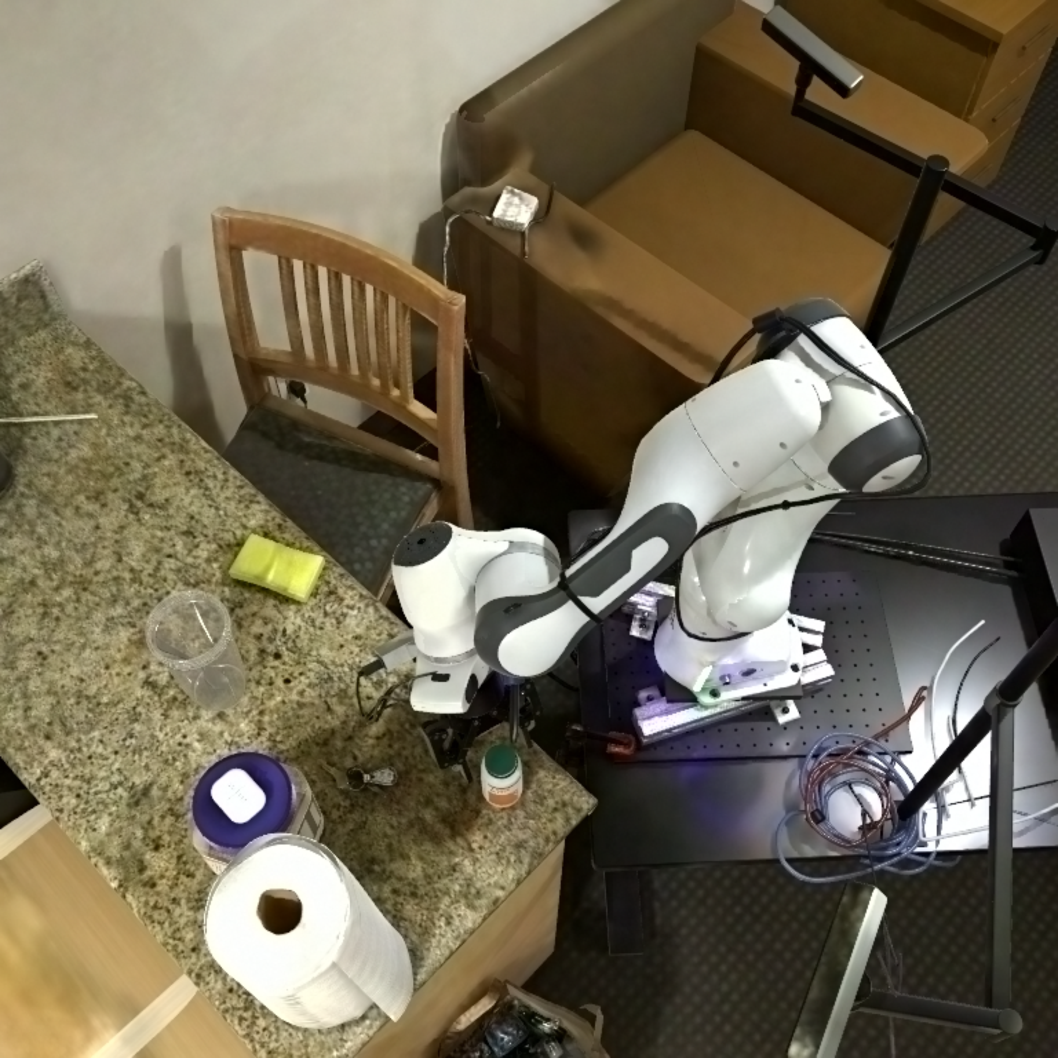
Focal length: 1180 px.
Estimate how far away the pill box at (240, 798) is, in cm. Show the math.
Actual size: about 5.8 cm
Opposite edges: (220, 778), (256, 814)
Size in the image = sqrt((256 - 220)^2 + (814 - 778)^2) = 51 px
Distance from the camera = focal length * actual size / size in the image = 1180 * 5.8 / 51 = 134.2 cm
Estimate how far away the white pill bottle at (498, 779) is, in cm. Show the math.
Actual size: about 5.1 cm
Opposite edges: (481, 779), (522, 779)
Size in the image = 522 - 481 = 41 px
Distance from the camera = focal length * actual size / size in the image = 1180 * 5.1 / 41 = 146.8 cm
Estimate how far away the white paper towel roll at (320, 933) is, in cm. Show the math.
Actual size: about 15.0 cm
Opposite edges: (256, 998), (364, 890)
Size in the image = sqrt((364 - 256)^2 + (998 - 890)^2) = 153 px
Distance from the camera = focal length * actual size / size in the image = 1180 * 15.0 / 153 = 115.7 cm
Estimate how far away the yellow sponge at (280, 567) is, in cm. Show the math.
Actual size: about 12.0 cm
Opposite edges: (239, 553), (316, 580)
Size in the image = sqrt((316 - 239)^2 + (580 - 553)^2) = 82 px
Distance from the camera = focal length * actual size / size in the image = 1180 * 12.0 / 82 = 172.7 cm
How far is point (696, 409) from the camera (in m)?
1.166
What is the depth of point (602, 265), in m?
2.364
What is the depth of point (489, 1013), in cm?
204.4
